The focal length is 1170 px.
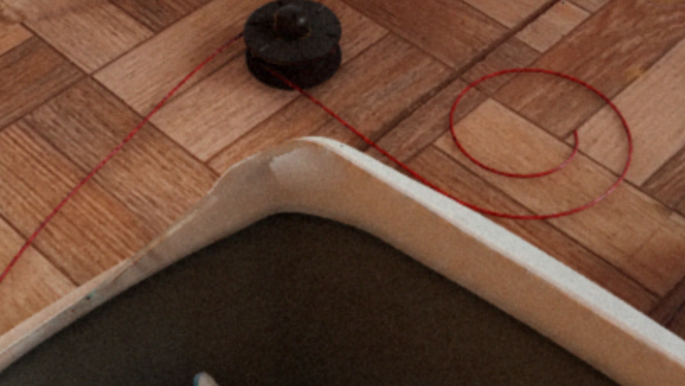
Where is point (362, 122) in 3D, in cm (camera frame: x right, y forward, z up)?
(1.1, 65.4, 3.9)

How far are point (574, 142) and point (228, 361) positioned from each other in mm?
254

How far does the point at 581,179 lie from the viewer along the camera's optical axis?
0.626m

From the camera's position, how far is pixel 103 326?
0.455 m

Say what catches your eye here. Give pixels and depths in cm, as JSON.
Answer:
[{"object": "dark trimmer spool", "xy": [283, 46], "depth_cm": 66.0}]

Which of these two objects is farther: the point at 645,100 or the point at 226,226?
the point at 645,100

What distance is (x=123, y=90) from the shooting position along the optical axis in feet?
2.199

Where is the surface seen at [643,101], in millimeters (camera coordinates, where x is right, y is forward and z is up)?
(169, 664, 51)

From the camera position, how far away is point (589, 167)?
63.1 cm

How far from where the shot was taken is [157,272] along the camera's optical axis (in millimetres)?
462

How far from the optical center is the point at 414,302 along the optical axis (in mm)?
467

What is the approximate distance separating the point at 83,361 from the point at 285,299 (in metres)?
0.088

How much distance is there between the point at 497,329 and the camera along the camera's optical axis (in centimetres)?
44.8

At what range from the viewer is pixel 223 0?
0.722m

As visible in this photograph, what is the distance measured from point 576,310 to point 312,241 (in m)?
0.131

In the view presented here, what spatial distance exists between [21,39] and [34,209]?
13.7 cm

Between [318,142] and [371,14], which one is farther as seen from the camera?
[371,14]
